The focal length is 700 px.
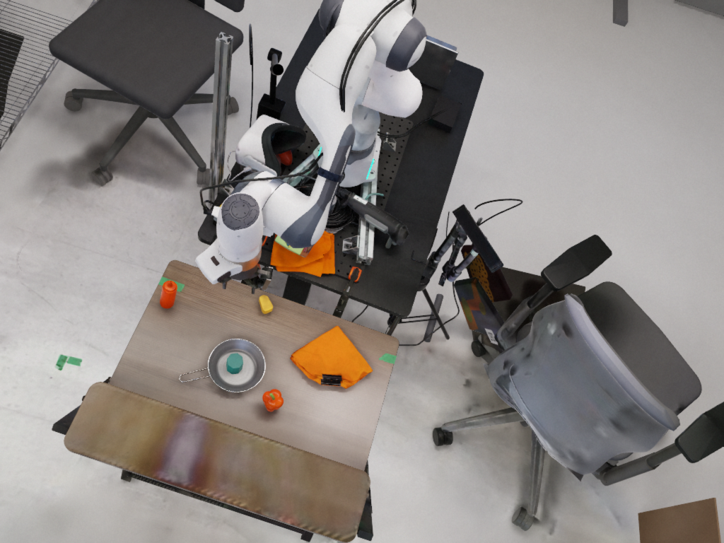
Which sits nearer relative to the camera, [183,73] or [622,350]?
[622,350]

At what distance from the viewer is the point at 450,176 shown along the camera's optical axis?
2.13m

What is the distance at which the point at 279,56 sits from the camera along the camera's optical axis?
1909mm

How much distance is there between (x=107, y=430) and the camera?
1452 millimetres

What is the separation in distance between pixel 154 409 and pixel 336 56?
816 millimetres

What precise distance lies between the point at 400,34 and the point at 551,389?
42.96 inches

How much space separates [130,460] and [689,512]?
5.738 ft

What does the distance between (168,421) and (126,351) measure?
269 mm

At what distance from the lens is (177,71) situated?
7.770 feet

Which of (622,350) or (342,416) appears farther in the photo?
(622,350)

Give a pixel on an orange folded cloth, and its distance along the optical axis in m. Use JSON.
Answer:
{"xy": [321, 355], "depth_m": 1.753}

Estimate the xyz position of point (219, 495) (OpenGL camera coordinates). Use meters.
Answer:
(-0.291, -0.458, -1.441)

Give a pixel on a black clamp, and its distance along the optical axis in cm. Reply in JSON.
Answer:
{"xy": [341, 305], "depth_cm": 187.6}

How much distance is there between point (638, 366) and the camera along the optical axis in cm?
217.4

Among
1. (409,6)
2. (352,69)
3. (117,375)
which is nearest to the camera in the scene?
(352,69)

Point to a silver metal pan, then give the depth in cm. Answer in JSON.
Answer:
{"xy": [217, 370], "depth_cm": 169.3}

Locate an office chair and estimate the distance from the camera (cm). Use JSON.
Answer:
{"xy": [148, 40], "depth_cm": 240.4}

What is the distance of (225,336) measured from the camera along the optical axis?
5.707ft

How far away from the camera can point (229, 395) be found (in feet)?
5.49

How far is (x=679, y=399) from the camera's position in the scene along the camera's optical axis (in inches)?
84.19

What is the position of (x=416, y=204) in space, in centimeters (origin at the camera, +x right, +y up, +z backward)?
(16.0, 19.5, -205.3)
